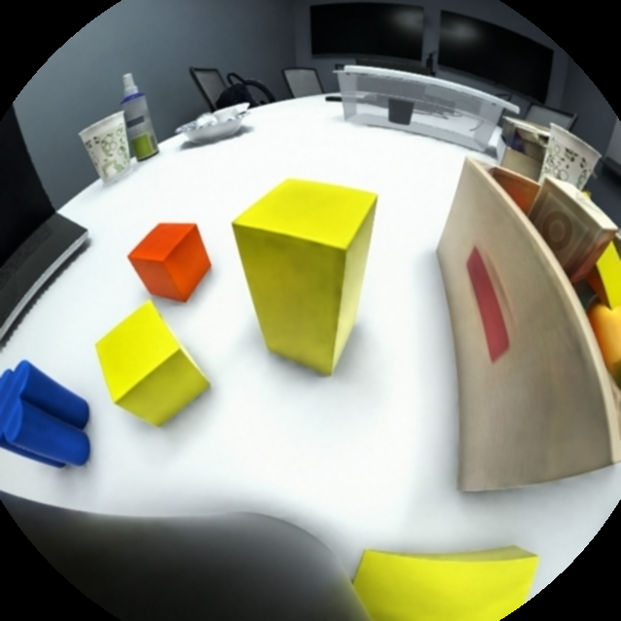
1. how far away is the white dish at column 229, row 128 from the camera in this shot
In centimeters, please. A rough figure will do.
~35 centimetres.
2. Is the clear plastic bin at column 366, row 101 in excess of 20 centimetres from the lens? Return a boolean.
True
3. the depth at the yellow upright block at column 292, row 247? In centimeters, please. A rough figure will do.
~5 centimetres.
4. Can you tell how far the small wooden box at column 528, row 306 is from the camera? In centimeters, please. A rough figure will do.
~5 centimetres.
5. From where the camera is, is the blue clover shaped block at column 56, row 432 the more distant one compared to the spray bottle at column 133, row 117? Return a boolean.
False
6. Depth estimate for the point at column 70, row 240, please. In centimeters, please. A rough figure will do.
~16 centimetres.
